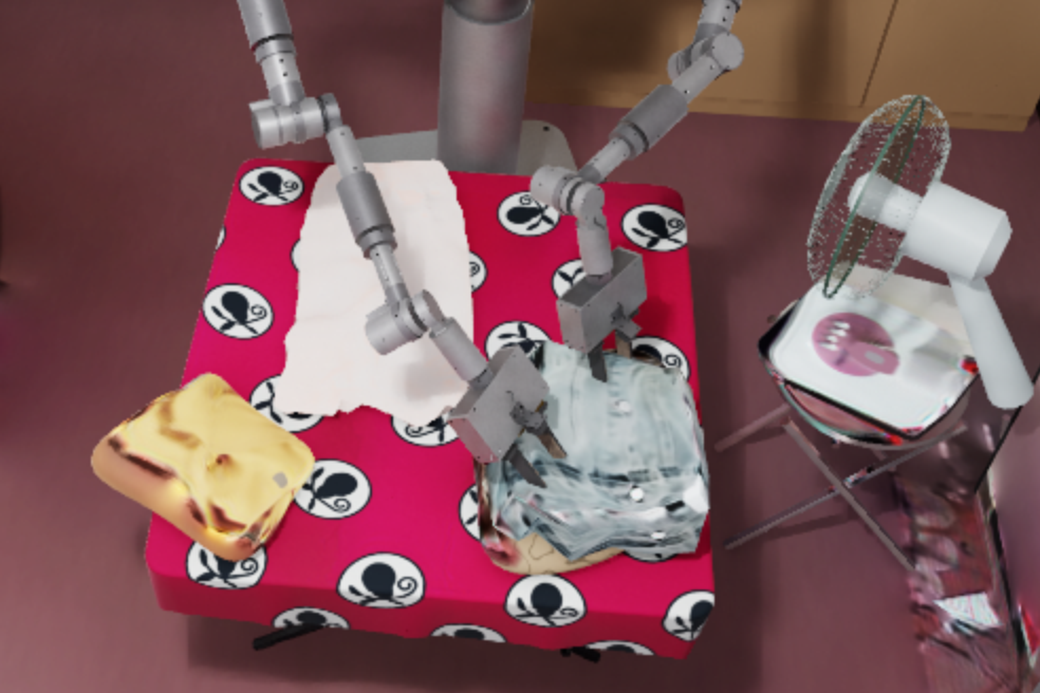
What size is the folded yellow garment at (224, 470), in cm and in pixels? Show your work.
True span ~ 27.4 cm
Endpoints: (135, 412), (285, 510)
Span in the image = sqrt((285 - 135)**2 + (510 - 412)**2) = 179 px
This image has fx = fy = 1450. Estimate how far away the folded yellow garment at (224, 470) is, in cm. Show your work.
Depth = focal length * true span / span in the image = 1450 * 27.4 / 179 = 222.0 cm
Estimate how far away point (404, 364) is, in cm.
231.8
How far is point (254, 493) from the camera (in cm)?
209.6
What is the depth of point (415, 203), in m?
2.556
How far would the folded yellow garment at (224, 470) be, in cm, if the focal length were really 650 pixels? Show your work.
Depth = focal length * true span / span in the image = 650 * 27.4 / 179 = 99.5 cm
